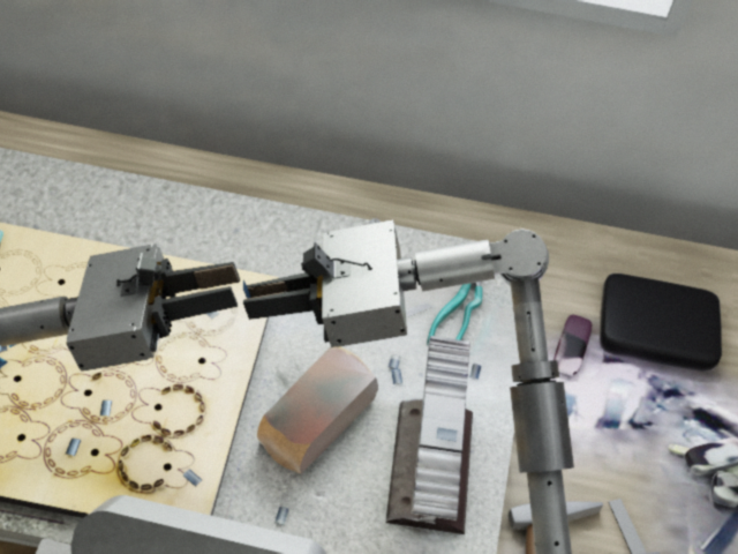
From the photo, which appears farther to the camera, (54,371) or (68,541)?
(54,371)

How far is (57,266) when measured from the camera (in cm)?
154.5

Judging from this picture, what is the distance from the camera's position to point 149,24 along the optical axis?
175.0 centimetres

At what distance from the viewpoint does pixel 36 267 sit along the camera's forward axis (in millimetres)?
1541

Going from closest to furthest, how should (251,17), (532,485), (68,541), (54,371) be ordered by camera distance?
(532,485), (68,541), (54,371), (251,17)

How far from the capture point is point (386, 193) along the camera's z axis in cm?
175.7

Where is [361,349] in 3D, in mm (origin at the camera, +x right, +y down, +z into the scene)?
(-11, 103, 1527)

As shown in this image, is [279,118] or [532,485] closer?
[532,485]

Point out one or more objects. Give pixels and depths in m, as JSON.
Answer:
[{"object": "ridged metal anvil", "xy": [436, 465], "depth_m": 1.299}, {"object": "black case", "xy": [686, 330], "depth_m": 1.588}, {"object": "reddish-brown block", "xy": [292, 417], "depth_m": 1.369}, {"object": "purple rounded block", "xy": [574, 334], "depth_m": 1.588}]

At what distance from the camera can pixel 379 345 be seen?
60.38 inches

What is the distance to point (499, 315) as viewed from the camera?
158.5 cm

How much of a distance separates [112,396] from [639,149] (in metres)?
0.94

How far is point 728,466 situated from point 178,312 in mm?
803

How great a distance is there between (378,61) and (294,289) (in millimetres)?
649

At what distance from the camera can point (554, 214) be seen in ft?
6.32

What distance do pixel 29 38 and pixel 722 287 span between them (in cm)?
122.0

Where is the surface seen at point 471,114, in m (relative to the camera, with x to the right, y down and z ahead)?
(0.170, -0.269, 1.777)

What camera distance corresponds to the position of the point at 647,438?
151.0 centimetres
